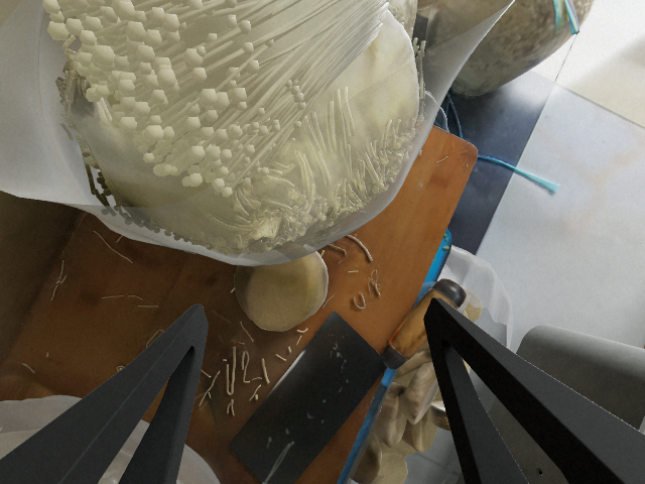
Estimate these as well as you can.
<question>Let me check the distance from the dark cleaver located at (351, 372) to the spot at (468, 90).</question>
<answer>Around 58.4 cm, point to point.</answer>
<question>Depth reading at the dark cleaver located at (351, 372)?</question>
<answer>Around 28.7 cm.</answer>
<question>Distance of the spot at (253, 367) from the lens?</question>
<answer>It's roughly 28.3 cm from the lens.</answer>
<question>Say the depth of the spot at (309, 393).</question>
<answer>Depth: 28.3 cm.</answer>
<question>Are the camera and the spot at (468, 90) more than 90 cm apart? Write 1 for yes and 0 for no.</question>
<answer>0</answer>
